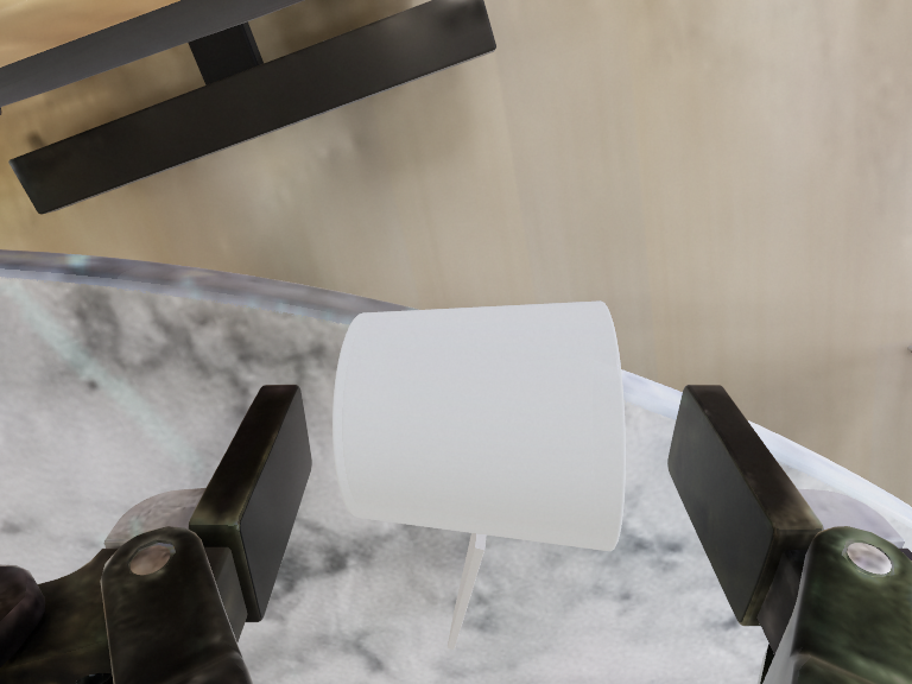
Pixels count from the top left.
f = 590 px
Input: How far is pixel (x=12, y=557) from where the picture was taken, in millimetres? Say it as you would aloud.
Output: one hundred sixty-three millimetres
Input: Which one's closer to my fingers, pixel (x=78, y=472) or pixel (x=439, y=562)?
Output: pixel (x=439, y=562)
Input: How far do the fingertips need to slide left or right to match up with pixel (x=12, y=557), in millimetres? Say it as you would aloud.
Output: left one hundred twenty-nine millimetres
